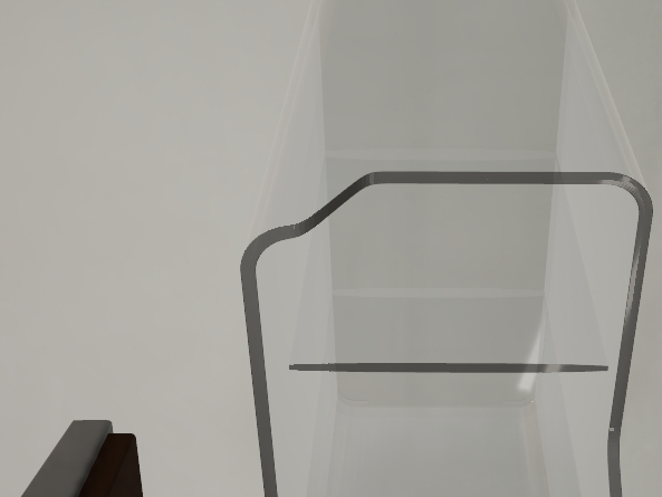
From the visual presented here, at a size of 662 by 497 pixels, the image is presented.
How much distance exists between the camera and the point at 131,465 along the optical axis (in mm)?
121

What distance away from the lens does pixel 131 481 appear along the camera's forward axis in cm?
12.1

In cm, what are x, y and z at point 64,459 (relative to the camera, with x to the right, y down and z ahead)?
(-2.9, 2.3, 11.7)

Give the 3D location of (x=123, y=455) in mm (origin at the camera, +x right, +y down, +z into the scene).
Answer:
(-23, 23, 119)

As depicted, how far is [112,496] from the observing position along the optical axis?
114mm

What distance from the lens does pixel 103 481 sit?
0.11 m

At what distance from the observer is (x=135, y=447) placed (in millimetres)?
123

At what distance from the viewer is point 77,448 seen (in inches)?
4.67

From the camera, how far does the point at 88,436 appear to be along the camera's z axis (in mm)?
121

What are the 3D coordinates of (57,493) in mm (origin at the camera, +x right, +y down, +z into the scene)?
(-28, 25, 111)

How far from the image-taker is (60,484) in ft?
0.37

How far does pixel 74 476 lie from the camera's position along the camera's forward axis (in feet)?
0.37
